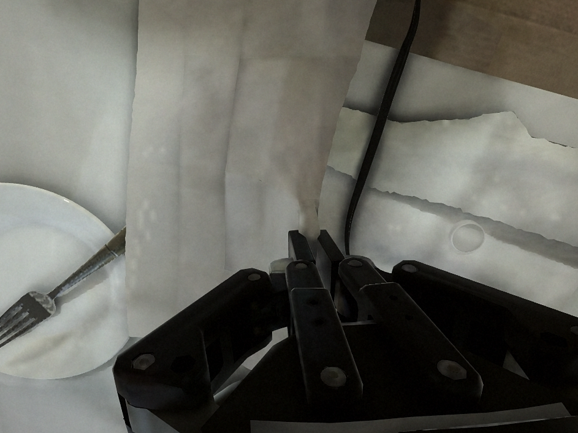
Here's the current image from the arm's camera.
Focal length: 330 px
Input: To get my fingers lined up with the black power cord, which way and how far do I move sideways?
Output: 8.4 centimeters right
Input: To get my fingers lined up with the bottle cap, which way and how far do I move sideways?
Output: 14.0 centimeters right
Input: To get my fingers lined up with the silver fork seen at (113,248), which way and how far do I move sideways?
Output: 12.9 centimeters left
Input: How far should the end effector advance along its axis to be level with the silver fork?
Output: 7.7 centimeters
